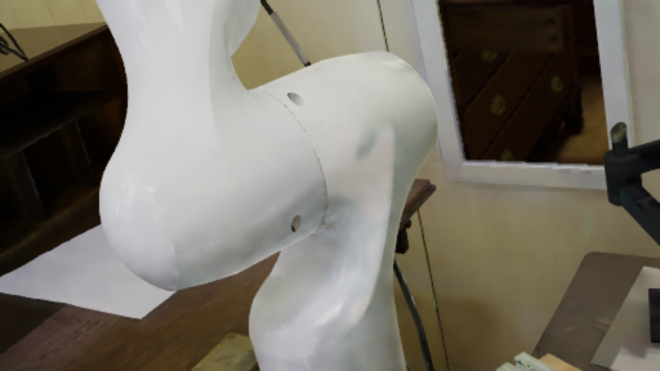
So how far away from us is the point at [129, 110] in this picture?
Approx. 59.2 centimetres.
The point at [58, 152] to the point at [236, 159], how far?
Approx. 108.0 centimetres.
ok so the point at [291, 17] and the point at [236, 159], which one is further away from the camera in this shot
The point at [291, 17].
